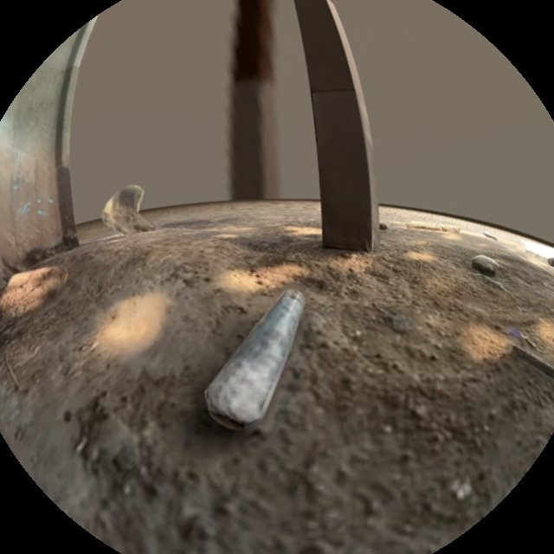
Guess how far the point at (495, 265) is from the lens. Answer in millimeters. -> 170 millimetres
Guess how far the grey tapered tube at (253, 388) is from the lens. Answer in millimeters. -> 56 millimetres
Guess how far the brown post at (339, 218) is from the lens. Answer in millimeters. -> 230 millimetres
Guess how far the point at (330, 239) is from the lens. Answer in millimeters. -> 237 millimetres
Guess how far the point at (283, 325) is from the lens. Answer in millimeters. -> 89 millimetres
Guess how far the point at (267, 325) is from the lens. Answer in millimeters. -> 86 millimetres
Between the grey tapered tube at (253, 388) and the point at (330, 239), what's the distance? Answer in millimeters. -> 205 millimetres
